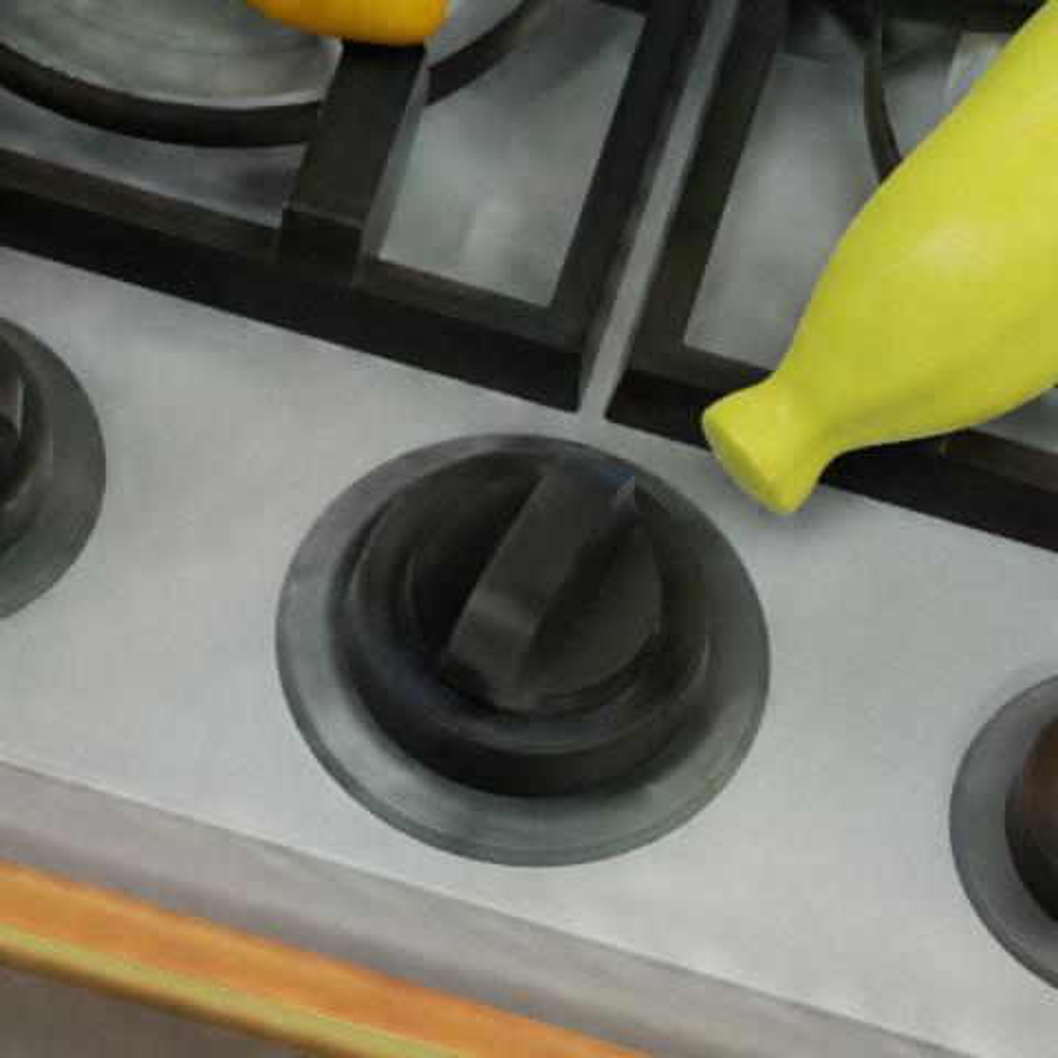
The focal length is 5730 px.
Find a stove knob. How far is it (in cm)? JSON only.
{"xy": [578, 600], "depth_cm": 68.6}
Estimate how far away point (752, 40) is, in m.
0.74
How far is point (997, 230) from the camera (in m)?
0.68
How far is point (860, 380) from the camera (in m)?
0.68
